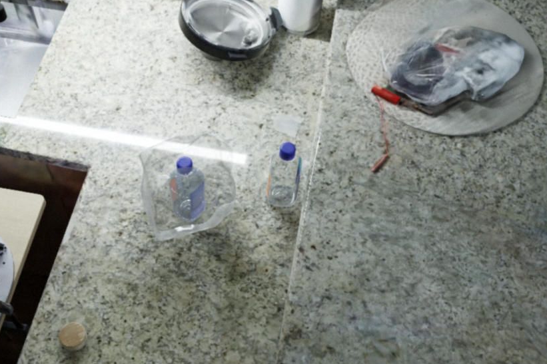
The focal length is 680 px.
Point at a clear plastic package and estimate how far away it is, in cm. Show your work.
Pixel: (492, 62)
Endpoints: (393, 71), (523, 56)
Span in pixels = sqrt((523 - 393)**2 + (71 - 56)**2) = 131 px
Physical span ~ 28.7 cm
Depth = focal length * physical span / span in pixels = 680 * 28.7 / 131 = 149.0 cm
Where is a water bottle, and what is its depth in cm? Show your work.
Pixel: (286, 171)
Endpoints: (268, 177), (299, 180)
Span in pixels = sqrt((299 - 268)**2 + (180 - 177)**2) = 31 px
Physical span ~ 6.2 cm
Depth = focal length * physical span / span in pixels = 680 * 6.2 / 31 = 136.0 cm
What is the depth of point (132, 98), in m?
1.589
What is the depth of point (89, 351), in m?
1.273
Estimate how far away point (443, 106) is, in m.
1.422
